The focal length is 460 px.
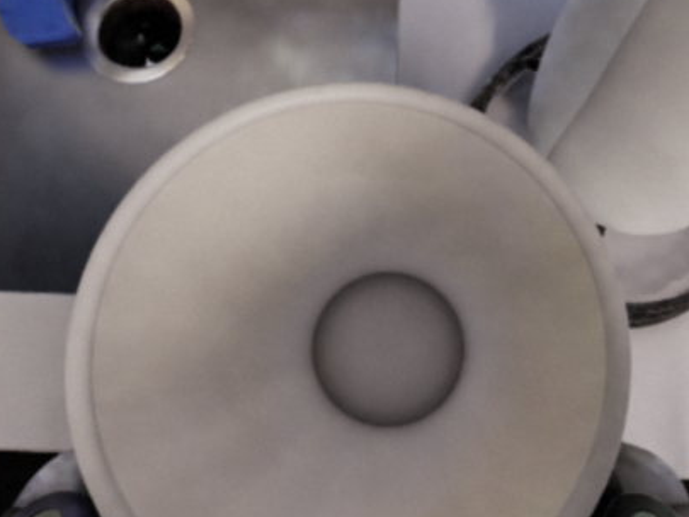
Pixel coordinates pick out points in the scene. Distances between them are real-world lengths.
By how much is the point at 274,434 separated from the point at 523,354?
0.220 feet

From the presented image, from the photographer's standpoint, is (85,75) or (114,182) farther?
(85,75)

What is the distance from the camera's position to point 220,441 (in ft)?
0.34

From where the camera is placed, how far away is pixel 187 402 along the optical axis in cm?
10.0

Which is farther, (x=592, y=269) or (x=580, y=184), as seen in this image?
(x=580, y=184)

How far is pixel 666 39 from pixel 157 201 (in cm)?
11.5

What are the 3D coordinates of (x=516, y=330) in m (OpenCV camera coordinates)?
(0.043, 0.018, 0.109)

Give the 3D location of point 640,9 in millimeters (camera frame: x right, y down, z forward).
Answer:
(71, -60, 101)

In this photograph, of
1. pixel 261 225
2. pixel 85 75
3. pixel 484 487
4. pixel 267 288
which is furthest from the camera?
pixel 85 75

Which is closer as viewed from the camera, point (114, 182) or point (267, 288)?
point (267, 288)

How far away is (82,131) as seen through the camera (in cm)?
49.3

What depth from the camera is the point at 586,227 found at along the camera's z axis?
6.9 cm

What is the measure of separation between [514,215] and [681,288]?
0.20 m

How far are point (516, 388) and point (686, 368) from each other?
17.7 centimetres

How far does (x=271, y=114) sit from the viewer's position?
8.3cm

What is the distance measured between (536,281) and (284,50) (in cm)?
44.9

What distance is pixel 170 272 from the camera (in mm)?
96

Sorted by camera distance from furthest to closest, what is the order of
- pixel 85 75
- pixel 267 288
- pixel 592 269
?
pixel 85 75 → pixel 267 288 → pixel 592 269

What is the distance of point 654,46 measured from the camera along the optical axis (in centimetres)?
10.2

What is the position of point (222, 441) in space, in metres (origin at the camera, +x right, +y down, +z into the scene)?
(-0.025, 0.039, 0.104)

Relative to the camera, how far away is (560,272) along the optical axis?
3.14 inches

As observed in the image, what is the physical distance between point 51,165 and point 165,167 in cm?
47.9

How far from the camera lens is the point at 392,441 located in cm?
15.1
